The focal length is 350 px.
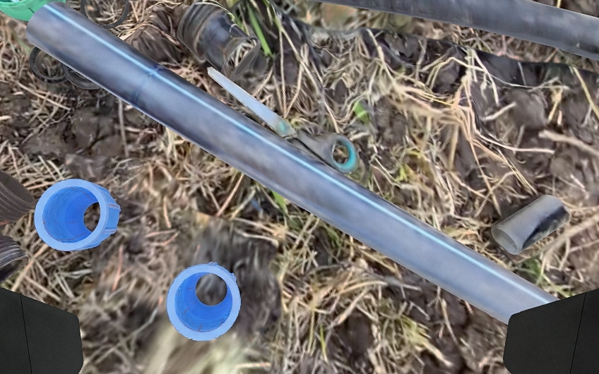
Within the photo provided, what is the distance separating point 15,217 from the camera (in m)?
0.26

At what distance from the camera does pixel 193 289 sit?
0.965 feet

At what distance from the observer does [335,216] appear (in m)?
0.18

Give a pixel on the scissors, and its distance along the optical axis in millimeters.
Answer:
(319, 148), 328 millimeters

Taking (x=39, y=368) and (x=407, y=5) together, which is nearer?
(x=39, y=368)

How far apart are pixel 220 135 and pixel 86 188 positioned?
0.480ft

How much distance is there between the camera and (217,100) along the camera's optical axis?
0.18 meters

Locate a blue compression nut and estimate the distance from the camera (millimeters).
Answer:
[63,212], 272 millimeters

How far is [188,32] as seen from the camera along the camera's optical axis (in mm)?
287

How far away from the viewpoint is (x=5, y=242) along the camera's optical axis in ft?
0.84

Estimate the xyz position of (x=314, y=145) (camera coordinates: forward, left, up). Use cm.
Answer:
(32.6, -1.2, 4.0)

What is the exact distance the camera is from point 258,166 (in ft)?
0.58

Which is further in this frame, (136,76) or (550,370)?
(136,76)

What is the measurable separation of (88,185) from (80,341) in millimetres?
219

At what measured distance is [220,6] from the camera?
0.29 m

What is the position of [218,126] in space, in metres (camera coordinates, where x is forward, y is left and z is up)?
(0.174, 0.042, 0.031)

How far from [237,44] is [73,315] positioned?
0.886ft

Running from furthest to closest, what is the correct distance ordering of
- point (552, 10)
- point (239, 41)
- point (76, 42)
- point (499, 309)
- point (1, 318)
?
point (552, 10)
point (239, 41)
point (499, 309)
point (76, 42)
point (1, 318)

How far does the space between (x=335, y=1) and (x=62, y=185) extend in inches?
10.98

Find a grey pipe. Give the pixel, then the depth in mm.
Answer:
(130,65), 169 mm
